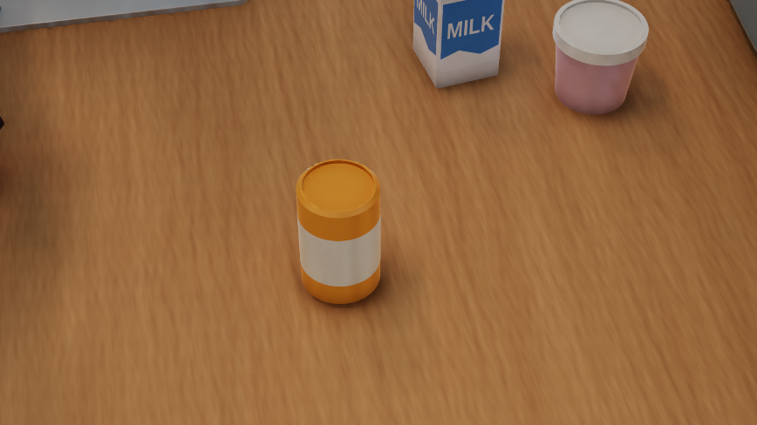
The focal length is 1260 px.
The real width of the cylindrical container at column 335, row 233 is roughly 4.2 cm.
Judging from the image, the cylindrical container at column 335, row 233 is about 7.6 cm long.
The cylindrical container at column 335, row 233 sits 62.2 cm from the camera.
